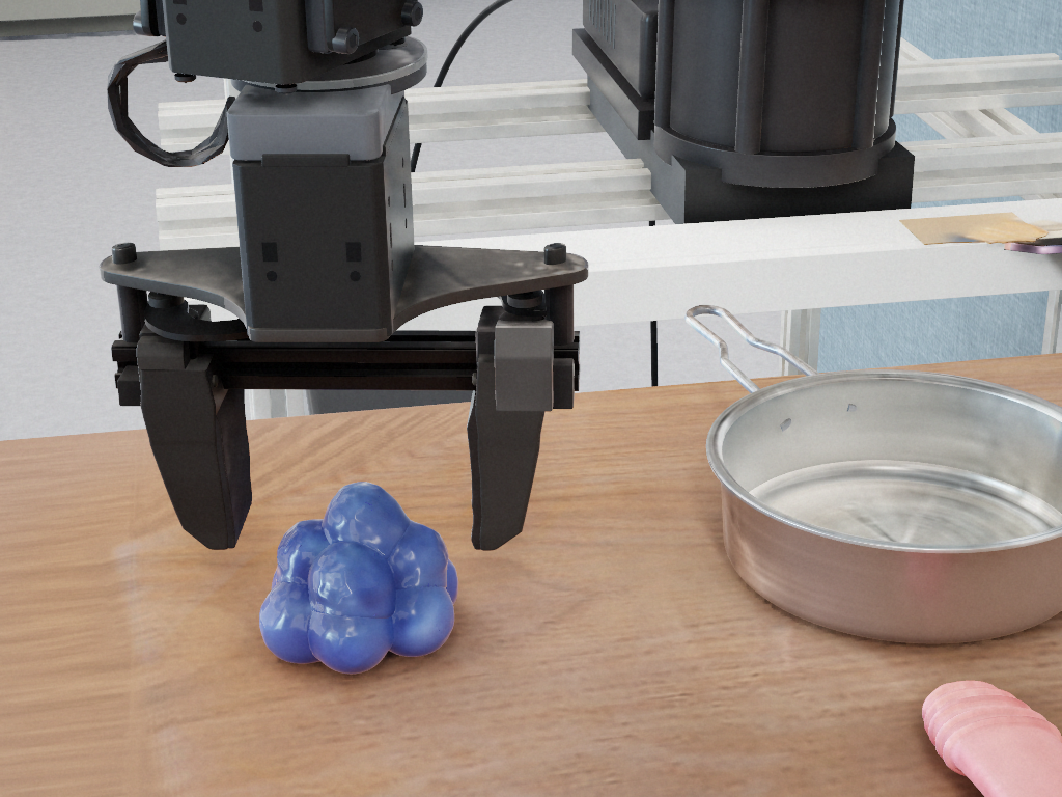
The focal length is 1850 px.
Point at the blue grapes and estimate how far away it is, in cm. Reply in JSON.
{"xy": [392, 566], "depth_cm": 41.6}
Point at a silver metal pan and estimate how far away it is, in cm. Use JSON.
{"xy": [827, 502], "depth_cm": 48.8}
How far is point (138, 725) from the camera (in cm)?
40.0
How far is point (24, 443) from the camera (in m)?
0.529
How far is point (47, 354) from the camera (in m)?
2.210
